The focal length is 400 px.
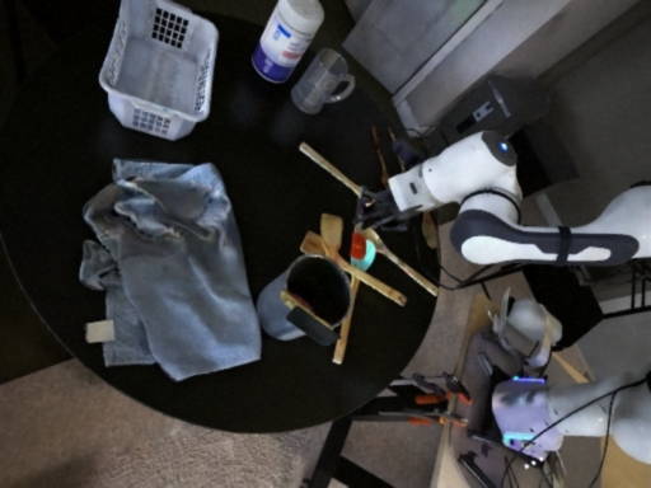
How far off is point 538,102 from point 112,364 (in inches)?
94.35

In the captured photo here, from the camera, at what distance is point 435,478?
941 mm

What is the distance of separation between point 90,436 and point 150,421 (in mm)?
168

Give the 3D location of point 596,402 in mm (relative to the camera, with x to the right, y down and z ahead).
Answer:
(582, 340, 855)

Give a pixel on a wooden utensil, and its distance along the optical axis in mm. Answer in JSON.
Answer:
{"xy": [370, 281], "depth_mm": 971}

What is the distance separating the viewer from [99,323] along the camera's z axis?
2.184ft

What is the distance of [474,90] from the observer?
2.212 meters

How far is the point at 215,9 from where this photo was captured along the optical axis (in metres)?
2.105

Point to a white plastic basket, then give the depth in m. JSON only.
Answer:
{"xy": [158, 66], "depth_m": 0.906}

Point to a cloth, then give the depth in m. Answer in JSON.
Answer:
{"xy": [160, 315], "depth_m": 0.710}

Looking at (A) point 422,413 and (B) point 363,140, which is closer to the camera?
(A) point 422,413

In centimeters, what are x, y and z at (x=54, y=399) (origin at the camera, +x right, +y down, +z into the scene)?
(-81.5, 46.7, 119.6)

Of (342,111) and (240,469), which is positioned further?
(240,469)

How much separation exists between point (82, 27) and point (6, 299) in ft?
2.833

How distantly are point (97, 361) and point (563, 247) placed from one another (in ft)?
2.480

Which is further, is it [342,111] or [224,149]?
[342,111]

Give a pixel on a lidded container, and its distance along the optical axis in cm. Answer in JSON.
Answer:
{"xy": [275, 42], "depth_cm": 97.0}

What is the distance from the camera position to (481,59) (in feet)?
6.875

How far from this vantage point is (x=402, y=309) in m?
1.024

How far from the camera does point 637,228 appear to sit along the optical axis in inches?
22.53

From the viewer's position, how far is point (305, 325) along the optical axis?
612 millimetres
